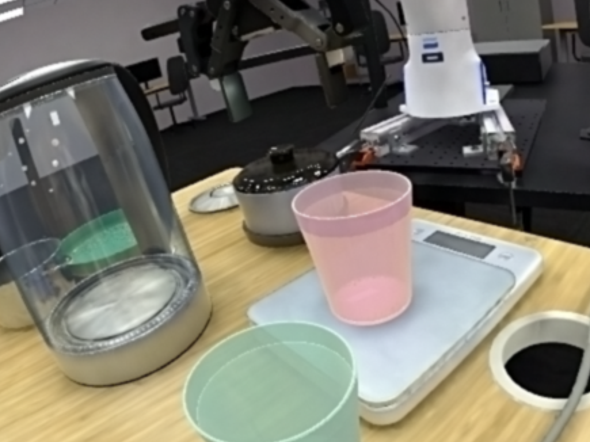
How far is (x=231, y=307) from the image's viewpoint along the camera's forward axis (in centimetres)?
38.3

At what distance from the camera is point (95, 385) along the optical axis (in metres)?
0.309

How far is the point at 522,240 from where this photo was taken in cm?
36.4

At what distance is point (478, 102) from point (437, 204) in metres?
0.185

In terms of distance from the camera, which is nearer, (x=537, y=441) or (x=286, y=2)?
(x=537, y=441)

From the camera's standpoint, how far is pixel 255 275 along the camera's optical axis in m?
0.425

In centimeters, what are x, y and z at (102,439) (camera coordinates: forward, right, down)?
(25.8, -13.5, 15.1)

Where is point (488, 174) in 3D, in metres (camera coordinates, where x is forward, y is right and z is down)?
(0.595, 0.283, -0.068)

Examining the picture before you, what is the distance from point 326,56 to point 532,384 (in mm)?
1197

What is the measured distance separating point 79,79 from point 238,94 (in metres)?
0.127

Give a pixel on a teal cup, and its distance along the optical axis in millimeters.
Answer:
(235, 400), 208 millimeters

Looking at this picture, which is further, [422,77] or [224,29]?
[422,77]

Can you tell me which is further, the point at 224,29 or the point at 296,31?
the point at 224,29

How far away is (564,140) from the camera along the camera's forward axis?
0.655 metres

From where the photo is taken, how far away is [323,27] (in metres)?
0.280

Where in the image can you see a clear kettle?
[73, 270]

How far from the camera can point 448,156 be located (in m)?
0.668

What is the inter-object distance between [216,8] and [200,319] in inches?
9.63

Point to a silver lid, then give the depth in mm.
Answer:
(210,202), 635 mm

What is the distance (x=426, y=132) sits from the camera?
2.597 feet

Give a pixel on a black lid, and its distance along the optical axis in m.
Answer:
(277, 175), 0.447 m

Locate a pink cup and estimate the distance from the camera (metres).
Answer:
(338, 228), 0.241 metres
